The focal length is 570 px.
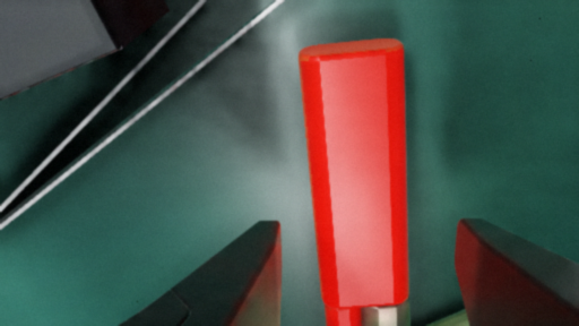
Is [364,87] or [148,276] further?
[148,276]

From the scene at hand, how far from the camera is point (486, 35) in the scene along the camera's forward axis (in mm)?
115

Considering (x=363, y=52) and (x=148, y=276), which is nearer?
(x=363, y=52)

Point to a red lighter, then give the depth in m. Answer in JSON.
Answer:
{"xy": [373, 224], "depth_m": 0.121}

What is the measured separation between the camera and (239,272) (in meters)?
0.081

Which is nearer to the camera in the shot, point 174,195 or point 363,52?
point 363,52

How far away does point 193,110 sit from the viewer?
0.123 meters

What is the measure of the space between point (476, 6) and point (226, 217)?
7.1cm

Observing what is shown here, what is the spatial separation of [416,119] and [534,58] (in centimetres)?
2.6

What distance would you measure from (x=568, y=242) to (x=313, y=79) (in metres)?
0.075

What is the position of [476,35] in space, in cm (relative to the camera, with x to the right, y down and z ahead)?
(3.8, -2.6, 11.5)

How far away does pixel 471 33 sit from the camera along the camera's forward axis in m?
0.115

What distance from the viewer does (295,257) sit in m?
0.138

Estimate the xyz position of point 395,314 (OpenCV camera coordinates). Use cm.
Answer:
(2.4, 3.5, 13.1)

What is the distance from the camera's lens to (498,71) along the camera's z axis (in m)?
0.118

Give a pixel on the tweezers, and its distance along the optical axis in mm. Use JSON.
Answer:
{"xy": [160, 99], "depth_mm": 112}

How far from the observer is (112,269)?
0.461 ft

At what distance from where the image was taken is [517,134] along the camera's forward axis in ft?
0.405

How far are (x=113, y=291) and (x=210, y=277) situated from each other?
0.074 m
